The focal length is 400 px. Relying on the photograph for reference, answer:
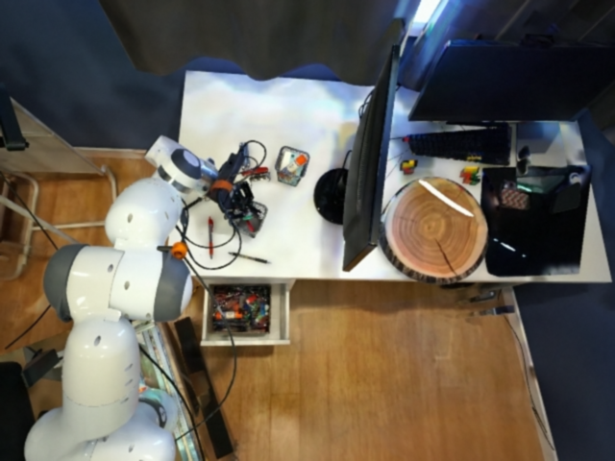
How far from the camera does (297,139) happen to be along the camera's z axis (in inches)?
55.42

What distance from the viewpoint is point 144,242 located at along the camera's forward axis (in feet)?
2.09

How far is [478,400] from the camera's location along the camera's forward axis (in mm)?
1950

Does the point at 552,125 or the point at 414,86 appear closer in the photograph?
the point at 414,86

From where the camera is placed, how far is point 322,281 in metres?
2.02

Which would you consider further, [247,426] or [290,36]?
[247,426]

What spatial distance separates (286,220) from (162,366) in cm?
57.2

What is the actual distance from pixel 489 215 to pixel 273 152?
2.622 feet

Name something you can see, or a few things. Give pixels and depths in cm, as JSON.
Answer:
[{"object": "black keyboard", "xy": [471, 144], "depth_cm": 146.2}, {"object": "wood slice", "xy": [437, 223], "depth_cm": 130.0}, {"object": "large black monitor", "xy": [524, 84], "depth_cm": 128.0}, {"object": "flat black slab", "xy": [540, 241], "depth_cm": 140.6}]

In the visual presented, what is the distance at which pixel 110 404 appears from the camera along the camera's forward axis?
0.59m

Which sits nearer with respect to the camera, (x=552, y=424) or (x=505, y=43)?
(x=505, y=43)

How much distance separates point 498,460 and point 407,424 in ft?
1.52

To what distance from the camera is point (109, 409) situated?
0.60 meters

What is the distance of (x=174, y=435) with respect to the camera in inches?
42.07

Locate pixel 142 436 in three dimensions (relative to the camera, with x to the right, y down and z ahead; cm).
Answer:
(-29.2, 36.5, 70.1)

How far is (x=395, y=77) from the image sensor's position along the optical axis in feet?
3.33

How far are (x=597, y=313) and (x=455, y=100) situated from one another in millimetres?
1024

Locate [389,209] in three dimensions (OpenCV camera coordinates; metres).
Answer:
(0.270, -0.068, 1.303)
